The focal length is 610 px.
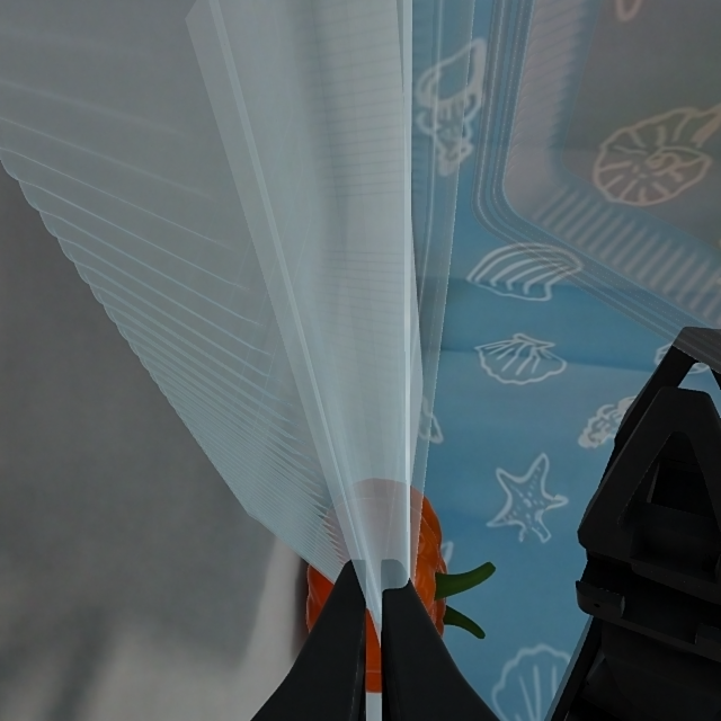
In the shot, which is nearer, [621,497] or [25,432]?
[25,432]

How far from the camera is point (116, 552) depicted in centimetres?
11.6

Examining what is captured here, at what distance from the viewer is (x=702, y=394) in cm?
20.1

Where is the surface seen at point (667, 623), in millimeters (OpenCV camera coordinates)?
(120, 103, 240)

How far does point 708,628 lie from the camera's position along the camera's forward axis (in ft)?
0.746

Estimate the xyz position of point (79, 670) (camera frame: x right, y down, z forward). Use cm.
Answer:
(-4.9, 5.4, 10.7)

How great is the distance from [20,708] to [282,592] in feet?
0.456

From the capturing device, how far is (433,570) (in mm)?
256

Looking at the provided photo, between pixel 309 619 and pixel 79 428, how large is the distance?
0.582ft

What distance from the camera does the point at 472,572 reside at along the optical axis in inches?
10.66

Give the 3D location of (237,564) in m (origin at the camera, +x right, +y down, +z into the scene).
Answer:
(-0.036, 0.060, 0.179)

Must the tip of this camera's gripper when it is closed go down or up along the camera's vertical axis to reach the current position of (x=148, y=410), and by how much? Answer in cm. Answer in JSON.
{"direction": "up", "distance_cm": 2.9}

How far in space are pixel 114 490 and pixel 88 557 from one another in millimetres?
12

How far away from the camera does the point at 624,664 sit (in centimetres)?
29.2

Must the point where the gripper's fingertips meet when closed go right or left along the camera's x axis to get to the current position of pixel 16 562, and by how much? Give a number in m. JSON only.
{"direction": "left", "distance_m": 0.053}

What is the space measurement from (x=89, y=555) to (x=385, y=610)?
56 millimetres

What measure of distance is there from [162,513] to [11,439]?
1.99 inches

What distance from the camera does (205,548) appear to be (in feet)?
0.512

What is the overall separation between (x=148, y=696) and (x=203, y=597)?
0.028m

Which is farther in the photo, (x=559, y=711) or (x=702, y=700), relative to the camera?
(x=559, y=711)

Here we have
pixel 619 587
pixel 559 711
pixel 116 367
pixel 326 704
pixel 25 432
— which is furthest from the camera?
pixel 559 711

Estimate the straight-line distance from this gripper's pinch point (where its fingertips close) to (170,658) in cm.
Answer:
6.5

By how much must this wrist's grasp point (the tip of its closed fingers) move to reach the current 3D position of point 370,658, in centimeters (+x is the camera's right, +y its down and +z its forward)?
(0.1, 7.6, 13.1)

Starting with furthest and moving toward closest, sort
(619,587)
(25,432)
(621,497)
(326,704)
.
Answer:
1. (619,587)
2. (621,497)
3. (25,432)
4. (326,704)

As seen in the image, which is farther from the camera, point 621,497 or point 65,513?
point 621,497

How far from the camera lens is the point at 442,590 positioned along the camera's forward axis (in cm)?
26.9

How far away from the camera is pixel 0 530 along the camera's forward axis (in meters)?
0.086
